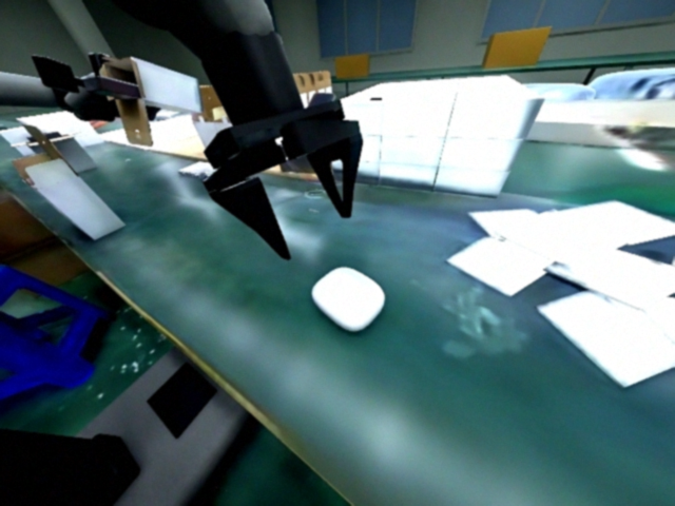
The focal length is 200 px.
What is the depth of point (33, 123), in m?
0.867
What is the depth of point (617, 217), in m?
0.313
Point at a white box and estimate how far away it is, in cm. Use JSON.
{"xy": [476, 118], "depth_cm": 32.1}
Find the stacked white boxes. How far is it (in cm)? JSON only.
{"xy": [469, 172], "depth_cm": 37.3}
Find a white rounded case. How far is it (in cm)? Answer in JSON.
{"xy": [357, 295], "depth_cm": 22.4}
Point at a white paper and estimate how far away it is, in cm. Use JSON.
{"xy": [608, 323], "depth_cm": 20.1}
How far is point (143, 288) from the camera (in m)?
0.289
